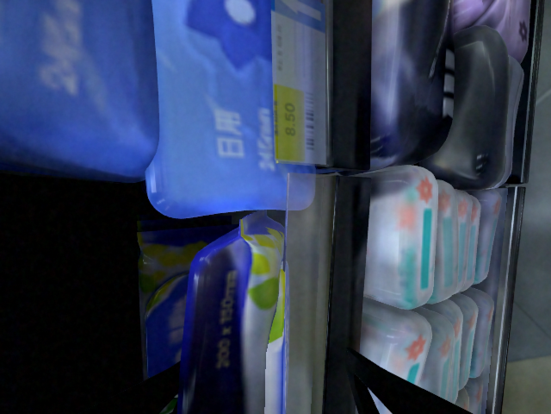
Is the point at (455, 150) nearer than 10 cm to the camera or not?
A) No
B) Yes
A
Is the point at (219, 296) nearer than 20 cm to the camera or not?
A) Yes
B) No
A
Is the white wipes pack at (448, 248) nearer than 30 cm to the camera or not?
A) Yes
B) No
A
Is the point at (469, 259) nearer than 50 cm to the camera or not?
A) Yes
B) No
A
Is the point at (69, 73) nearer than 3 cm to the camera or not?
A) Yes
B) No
B
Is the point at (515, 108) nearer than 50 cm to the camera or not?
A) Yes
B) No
A
